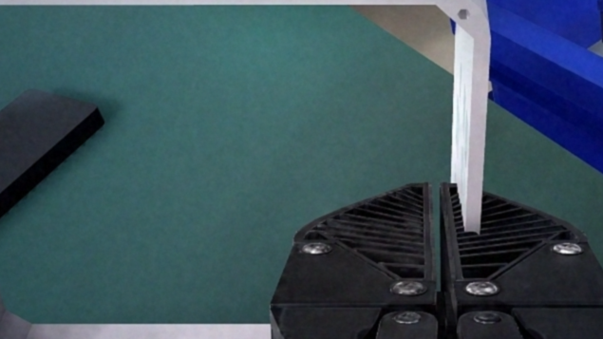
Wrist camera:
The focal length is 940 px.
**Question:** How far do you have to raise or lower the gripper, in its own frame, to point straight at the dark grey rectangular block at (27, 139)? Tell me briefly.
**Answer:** It's 2.7 cm down.

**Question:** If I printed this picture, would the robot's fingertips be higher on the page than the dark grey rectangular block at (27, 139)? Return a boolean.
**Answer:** False.

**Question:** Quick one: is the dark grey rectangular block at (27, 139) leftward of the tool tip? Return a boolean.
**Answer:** True

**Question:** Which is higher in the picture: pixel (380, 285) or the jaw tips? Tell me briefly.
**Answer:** The jaw tips are higher in the picture.

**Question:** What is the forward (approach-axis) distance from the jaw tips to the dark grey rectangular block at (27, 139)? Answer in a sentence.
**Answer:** Along the tool axis, the dark grey rectangular block at (27, 139) sits beyond the tool tip by 24.2 cm.

